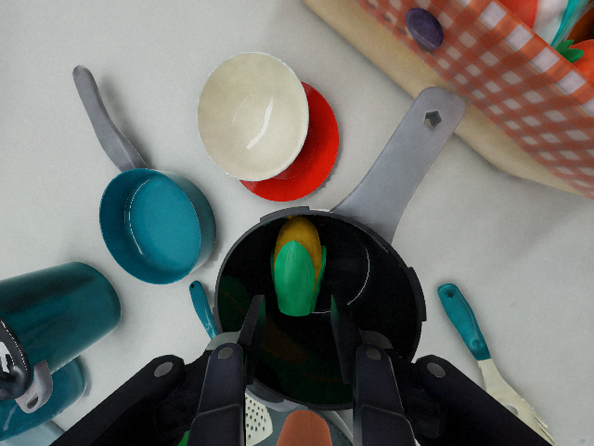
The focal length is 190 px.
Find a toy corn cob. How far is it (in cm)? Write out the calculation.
Pixel: (301, 293)
Opposite edges: (290, 315), (304, 217)
Size in the image = sqrt((304 - 290)^2 + (315 - 217)^2) = 99 px
Physical size ≈ 7.7 cm
Depth = focal length * physical size / size in the image = 190 * 7.7 / 99 = 14.8 cm
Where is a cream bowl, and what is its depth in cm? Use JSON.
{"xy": [251, 97], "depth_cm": 15.6}
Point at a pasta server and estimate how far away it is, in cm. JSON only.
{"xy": [506, 392], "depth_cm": 17.6}
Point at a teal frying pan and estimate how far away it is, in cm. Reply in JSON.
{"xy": [160, 232], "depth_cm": 21.0}
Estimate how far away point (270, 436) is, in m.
0.237
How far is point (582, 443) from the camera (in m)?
0.179
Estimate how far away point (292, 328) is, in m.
0.167
